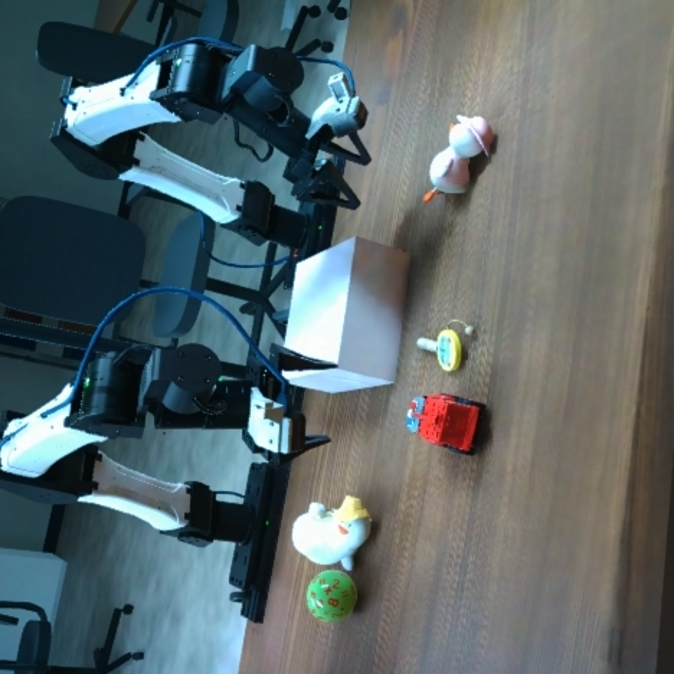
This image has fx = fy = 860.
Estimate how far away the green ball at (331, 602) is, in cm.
107.9
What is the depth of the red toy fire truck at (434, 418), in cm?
99.1
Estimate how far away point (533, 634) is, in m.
0.846
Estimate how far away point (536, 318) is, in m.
0.952
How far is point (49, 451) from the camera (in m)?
1.009
